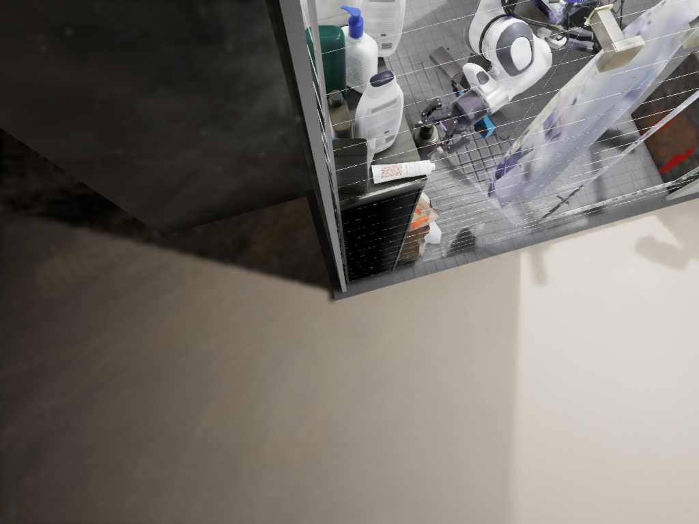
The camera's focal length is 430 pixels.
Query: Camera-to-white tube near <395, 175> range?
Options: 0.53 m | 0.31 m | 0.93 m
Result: 0.93 m
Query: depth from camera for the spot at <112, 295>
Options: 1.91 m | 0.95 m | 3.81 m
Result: 1.91 m
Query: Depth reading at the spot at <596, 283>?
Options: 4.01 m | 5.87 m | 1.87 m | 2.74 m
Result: 1.87 m
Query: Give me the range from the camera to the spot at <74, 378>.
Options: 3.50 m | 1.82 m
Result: 1.82 m
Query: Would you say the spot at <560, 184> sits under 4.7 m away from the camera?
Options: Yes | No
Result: Yes
